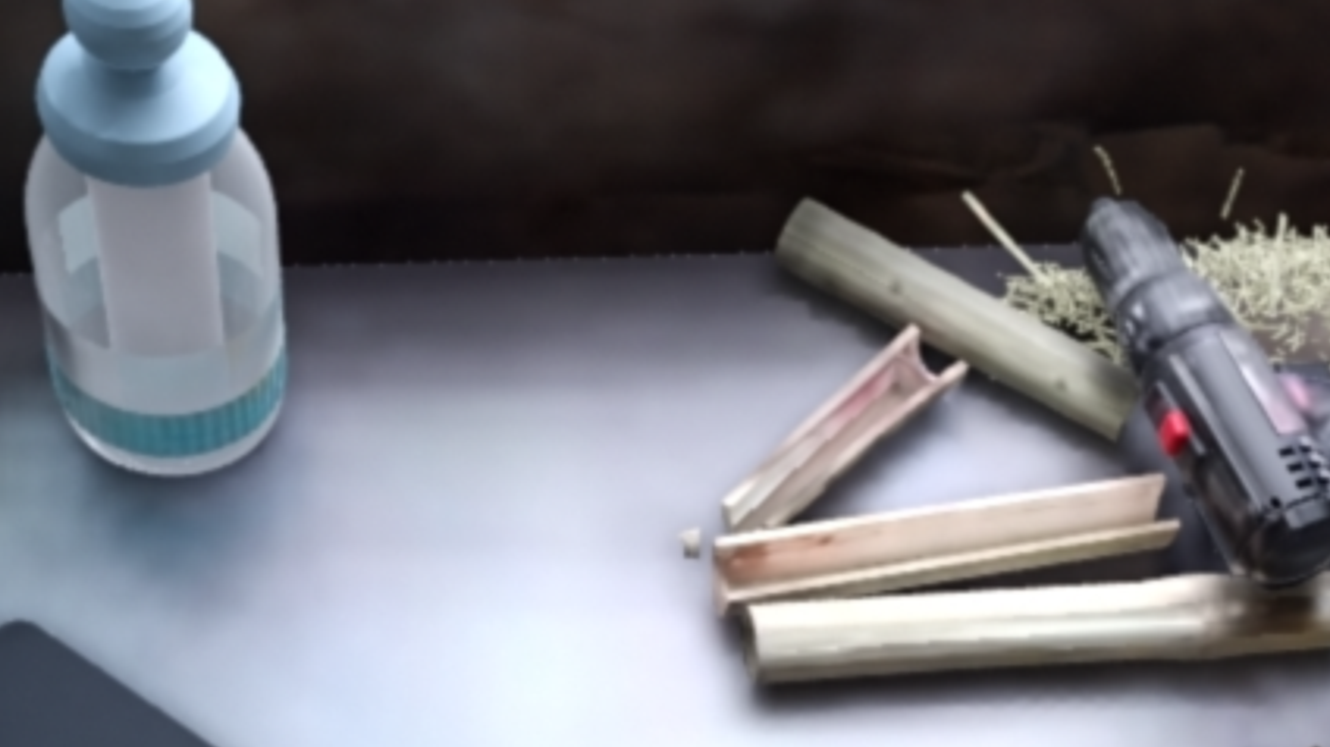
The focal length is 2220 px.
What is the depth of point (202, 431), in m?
0.840
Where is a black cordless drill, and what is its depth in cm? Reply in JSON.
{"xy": [1271, 434], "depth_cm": 89.2}
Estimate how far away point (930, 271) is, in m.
0.971
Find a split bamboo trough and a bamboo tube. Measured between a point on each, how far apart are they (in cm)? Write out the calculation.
Split bamboo trough: at (832, 572), depth ≈ 90.5 cm
Bamboo tube: at (942, 306), depth ≈ 96.5 cm
Gap in the image plane ≈ 12.6 cm
Depth gap = 96.5 - 90.5 = 6.0 cm
Straight-line distance = √(gap in the image plane² + depth gap²) = √(12.6² + 6.0²) = 14.0 cm
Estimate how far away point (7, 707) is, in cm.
79.1
